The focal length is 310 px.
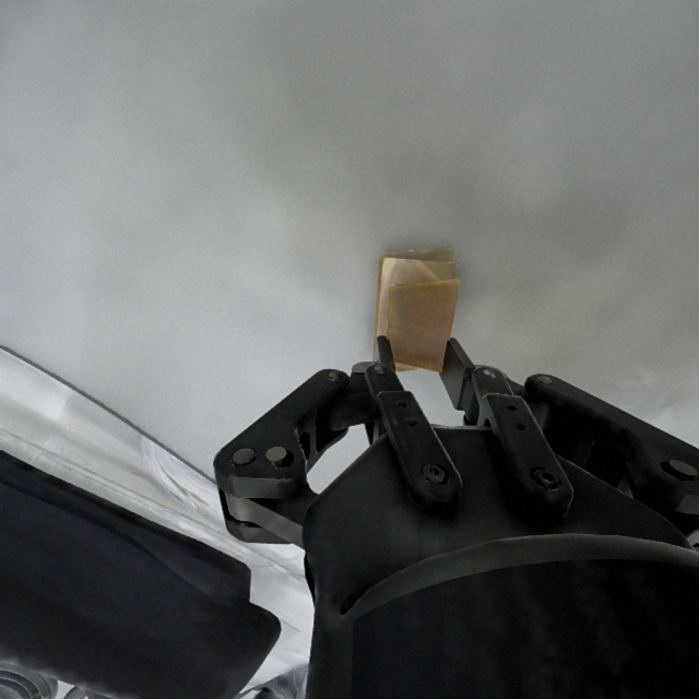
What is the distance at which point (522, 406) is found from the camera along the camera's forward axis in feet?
0.315

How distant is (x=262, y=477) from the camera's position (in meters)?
0.076

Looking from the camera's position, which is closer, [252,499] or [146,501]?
[252,499]

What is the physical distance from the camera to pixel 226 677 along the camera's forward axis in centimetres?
25.3

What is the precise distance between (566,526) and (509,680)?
0.167 ft

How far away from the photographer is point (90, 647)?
23.7 centimetres

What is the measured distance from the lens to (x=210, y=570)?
255 mm

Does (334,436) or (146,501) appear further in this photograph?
(146,501)

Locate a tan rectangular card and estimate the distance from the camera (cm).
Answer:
[426, 301], 15.1 cm

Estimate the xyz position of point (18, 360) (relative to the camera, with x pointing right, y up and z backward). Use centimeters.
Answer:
(-23.4, -0.8, -22.2)

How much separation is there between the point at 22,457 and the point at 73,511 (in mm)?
62

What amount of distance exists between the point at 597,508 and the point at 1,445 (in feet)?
1.207

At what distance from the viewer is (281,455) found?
3.16 inches

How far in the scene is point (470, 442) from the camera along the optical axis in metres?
0.090

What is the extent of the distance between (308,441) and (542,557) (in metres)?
0.078

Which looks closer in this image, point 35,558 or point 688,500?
point 688,500

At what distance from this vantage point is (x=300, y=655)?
0.342m

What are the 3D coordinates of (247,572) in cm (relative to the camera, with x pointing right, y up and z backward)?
(-9.0, -19.6, -27.6)
